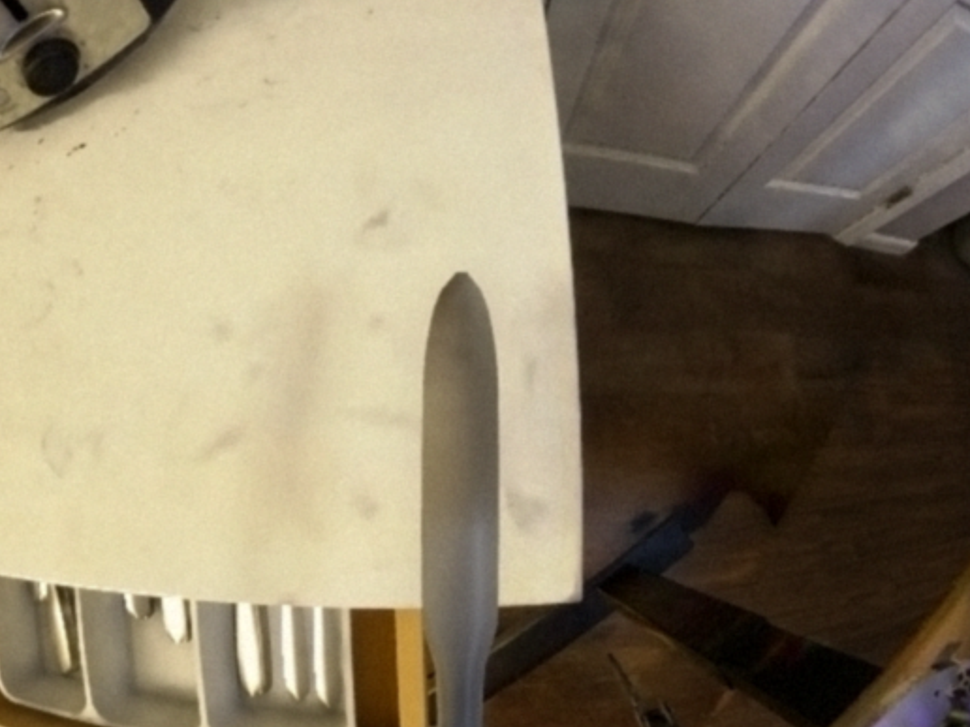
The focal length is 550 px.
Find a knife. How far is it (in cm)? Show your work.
Pixel: (459, 594)
Opposite edges: (425, 633), (496, 633)
Size in the image = 496 − 425 = 71 px
Actual size ≈ 1.8 cm
Depth = focal length × actual size ÷ size in the image = 550 × 1.8 ÷ 71 = 13.9 cm
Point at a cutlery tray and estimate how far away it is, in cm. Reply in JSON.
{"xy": [140, 656], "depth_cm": 33.9}
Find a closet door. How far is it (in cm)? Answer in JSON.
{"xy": [914, 66], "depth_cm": 52.1}
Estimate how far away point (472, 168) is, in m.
0.212
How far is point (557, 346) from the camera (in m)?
0.206
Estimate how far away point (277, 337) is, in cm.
20.0
